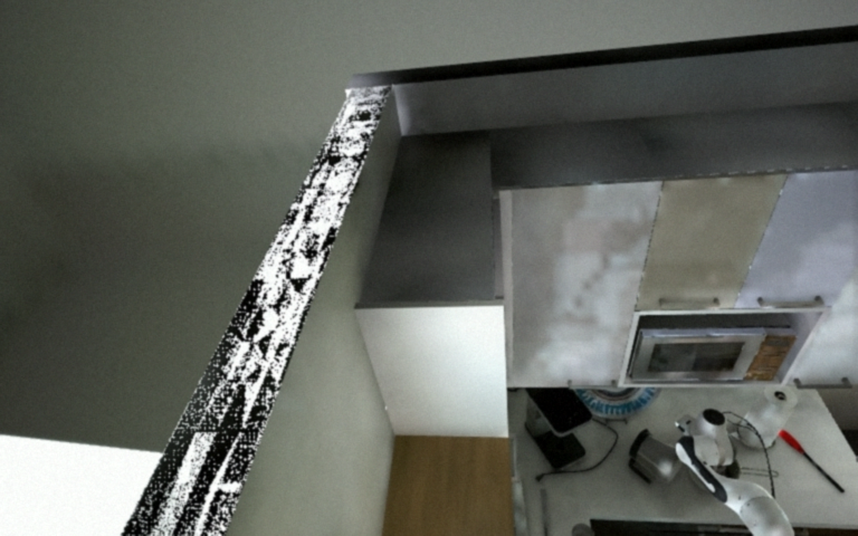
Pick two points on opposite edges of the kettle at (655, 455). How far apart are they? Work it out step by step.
Actual size ≈ 18.6 cm
Edge pixels: (642, 478), (665, 441)
Size in pixels = sqrt((665 - 642)^2 + (478 - 441)^2) = 44 px
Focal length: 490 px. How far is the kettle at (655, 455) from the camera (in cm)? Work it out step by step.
Depth = focal length * actual size / size in pixels = 490 * 18.6 / 44 = 207.1 cm
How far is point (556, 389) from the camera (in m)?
2.07
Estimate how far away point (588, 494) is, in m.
2.07
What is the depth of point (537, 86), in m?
1.51
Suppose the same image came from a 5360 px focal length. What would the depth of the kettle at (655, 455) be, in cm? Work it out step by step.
Depth = focal length * actual size / size in pixels = 5360 * 18.6 / 44 = 2265.8 cm
